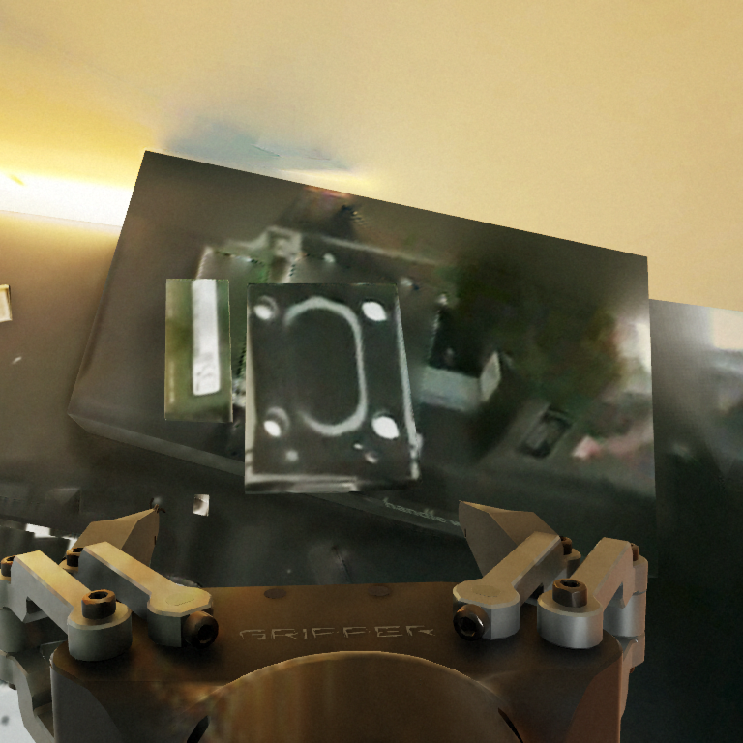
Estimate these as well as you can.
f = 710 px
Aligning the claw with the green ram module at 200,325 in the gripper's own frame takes 4.2 cm left and 5.6 cm up.
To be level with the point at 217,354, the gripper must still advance 7.8 cm.
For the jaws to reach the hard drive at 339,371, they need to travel 1.7 cm right, 3.7 cm up and 7.1 cm forward.
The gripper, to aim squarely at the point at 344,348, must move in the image up.
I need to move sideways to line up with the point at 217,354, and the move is 3.5 cm left.
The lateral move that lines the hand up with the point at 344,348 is 2.0 cm right.
